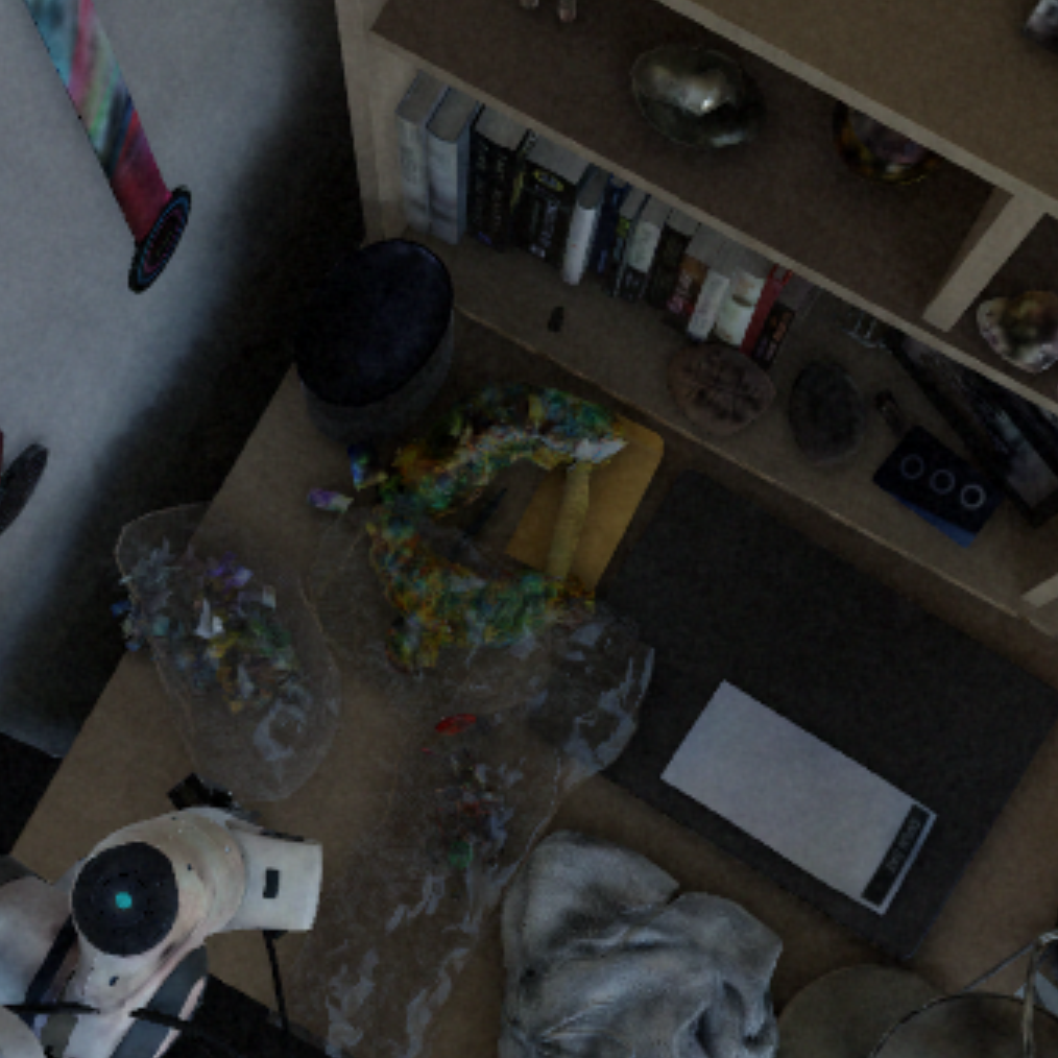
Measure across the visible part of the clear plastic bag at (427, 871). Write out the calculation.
True span ≈ 41.3 cm
Edges: (317, 1048), (600, 598)
Span in pixels = √((600 − 317)² + (1048 − 598)²) = 532 px
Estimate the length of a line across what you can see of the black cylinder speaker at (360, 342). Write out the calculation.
True span ≈ 12.4 cm
Edges: (295, 342), (453, 342)
Span in pixels = 453 − 295 = 158 px
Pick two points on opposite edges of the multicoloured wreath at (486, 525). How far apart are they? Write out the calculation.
True span ≈ 27.5 cm
Edges: (318, 622), (619, 450)
Span in pixels = √((619 − 318)² + (622 − 450)²) = 347 px
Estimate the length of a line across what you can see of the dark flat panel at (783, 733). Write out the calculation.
True span ≈ 25.1 cm
Edges: (714, 847), (878, 579)
Span in pixels = √((878 − 714)² + (847 − 579)²) = 314 px
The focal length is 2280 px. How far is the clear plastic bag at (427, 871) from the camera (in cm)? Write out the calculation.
Depth = focal length × true span ÷ span in pixels = 2280 × 41.3 ÷ 532 = 177.0 cm
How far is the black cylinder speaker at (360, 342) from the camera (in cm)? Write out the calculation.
Depth = focal length × true span ÷ span in pixels = 2280 × 12.4 ÷ 158 = 178.9 cm
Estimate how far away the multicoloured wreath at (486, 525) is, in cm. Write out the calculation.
Depth = focal length × true span ÷ span in pixels = 2280 × 27.5 ÷ 347 = 180.7 cm
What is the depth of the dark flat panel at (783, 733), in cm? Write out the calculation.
Depth = focal length × true span ÷ span in pixels = 2280 × 25.1 ÷ 314 = 182.3 cm
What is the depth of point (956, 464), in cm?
182.2
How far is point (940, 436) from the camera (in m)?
1.83
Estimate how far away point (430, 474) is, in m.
1.79
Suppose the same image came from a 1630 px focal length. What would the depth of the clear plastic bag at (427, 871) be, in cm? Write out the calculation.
Depth = focal length × true span ÷ span in pixels = 1630 × 41.3 ÷ 532 = 126.5 cm
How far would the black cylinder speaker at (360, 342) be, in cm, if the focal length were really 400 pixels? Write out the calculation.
Depth = focal length × true span ÷ span in pixels = 400 × 12.4 ÷ 158 = 31.4 cm
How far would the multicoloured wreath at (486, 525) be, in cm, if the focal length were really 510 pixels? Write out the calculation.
Depth = focal length × true span ÷ span in pixels = 510 × 27.5 ÷ 347 = 40.4 cm
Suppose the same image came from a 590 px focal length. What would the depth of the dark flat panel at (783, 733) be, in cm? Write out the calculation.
Depth = focal length × true span ÷ span in pixels = 590 × 25.1 ÷ 314 = 47.2 cm
